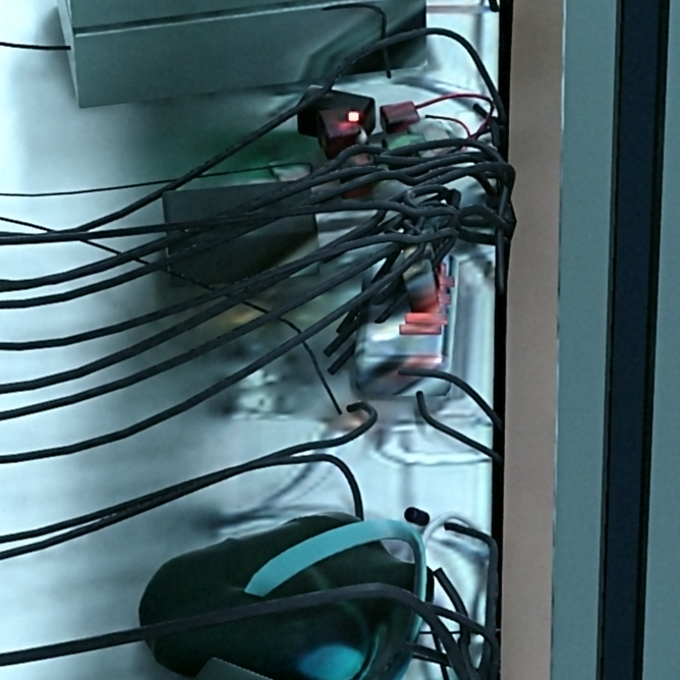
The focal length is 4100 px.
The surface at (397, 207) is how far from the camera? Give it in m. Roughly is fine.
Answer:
2.1 m
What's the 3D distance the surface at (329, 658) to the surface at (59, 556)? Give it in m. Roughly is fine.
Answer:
0.2 m
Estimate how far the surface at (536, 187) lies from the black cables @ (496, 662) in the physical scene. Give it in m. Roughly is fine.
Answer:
0.4 m
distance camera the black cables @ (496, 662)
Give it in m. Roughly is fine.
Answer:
1.9 m
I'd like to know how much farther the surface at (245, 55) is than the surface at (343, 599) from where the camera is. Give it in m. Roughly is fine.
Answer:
0.4 m
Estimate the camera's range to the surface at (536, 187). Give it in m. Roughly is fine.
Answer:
2.3 m
